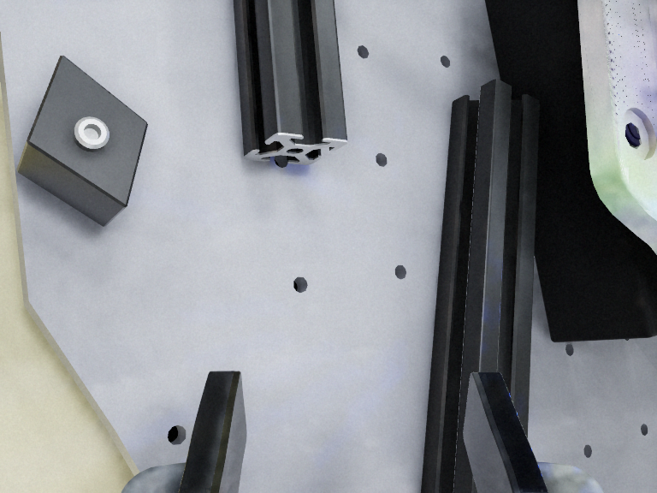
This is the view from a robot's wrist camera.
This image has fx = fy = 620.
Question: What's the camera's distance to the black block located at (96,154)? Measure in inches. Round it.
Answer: ~6 inches

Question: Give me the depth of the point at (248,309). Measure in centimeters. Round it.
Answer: ~19 centimeters

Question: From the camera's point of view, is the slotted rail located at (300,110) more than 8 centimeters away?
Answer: yes

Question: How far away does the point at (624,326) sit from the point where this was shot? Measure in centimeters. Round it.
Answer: ~23 centimeters

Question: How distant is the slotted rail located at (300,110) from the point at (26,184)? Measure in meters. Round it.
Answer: ~0.08 meters

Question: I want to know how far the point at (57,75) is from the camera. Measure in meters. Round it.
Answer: ~0.15 meters

